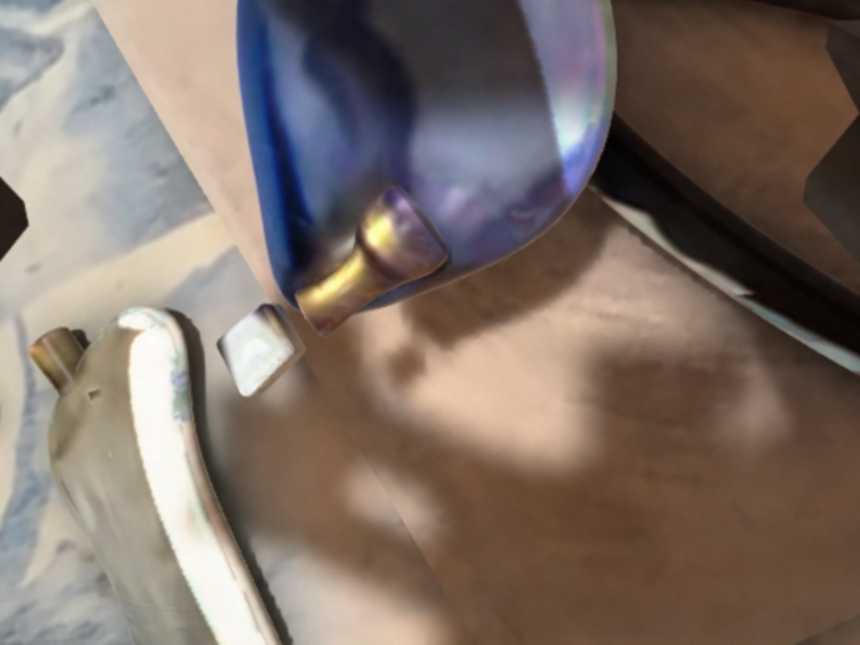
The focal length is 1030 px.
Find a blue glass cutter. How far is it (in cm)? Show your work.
Pixel: (474, 33)
Edges: (243, 113), (612, 113)
Span in the image = 612 - 243 = 369 px
Real span ≈ 5.1 cm
Depth = focal length × real span / span in the image = 1030 × 5.1 / 369 = 14.2 cm
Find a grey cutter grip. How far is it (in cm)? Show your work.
Pixel: (193, 584)
Edges: (72, 516), (208, 473)
Span in the image = √((208 - 72)² + (516 - 473)²) = 143 px
Real span ≈ 3.5 cm
Depth = focal length × real span / span in the image = 1030 × 3.5 / 143 = 25.2 cm
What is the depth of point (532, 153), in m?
0.138
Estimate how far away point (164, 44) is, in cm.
23.7
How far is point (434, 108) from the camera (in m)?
0.136
